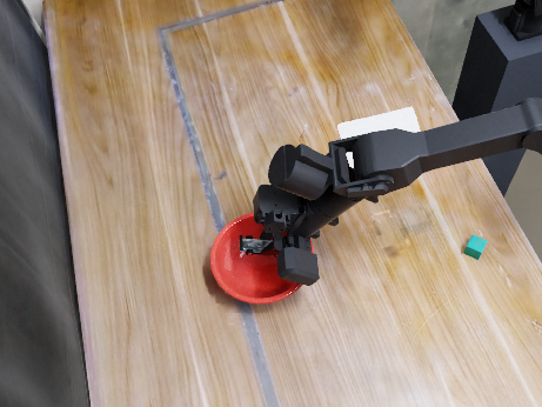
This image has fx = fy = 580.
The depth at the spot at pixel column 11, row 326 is 0.680 metres.
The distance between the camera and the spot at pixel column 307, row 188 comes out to 0.751 metres.
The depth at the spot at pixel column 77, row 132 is 1.168 metres.
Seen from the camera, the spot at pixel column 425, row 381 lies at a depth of 0.838 metres.
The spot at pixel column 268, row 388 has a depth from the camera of 0.850 metres.
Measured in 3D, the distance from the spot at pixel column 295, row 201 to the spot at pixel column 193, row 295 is 0.256 metres.
